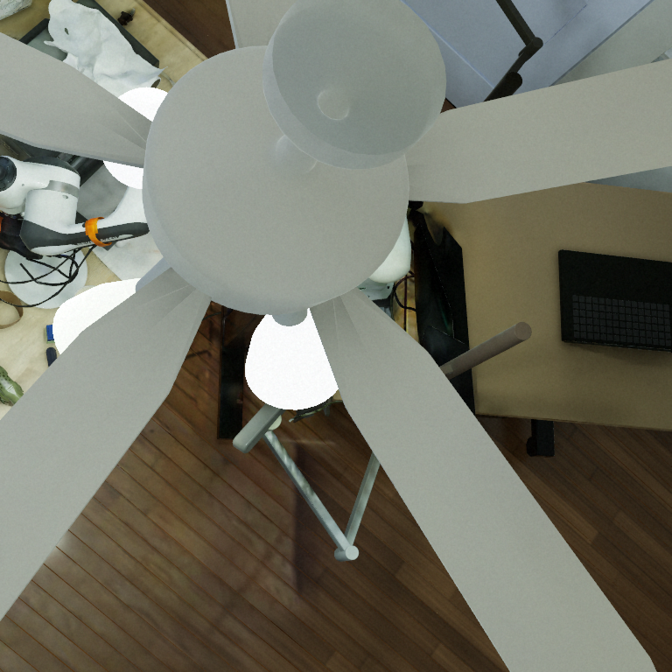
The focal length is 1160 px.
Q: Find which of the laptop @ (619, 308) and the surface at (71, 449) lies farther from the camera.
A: laptop @ (619, 308)
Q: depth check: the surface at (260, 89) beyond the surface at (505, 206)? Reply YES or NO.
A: NO
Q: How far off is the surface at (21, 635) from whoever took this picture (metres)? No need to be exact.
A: 3.2
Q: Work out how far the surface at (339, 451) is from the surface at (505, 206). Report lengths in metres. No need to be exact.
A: 1.0
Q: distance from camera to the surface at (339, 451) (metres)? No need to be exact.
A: 3.6
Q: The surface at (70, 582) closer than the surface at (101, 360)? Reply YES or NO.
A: NO
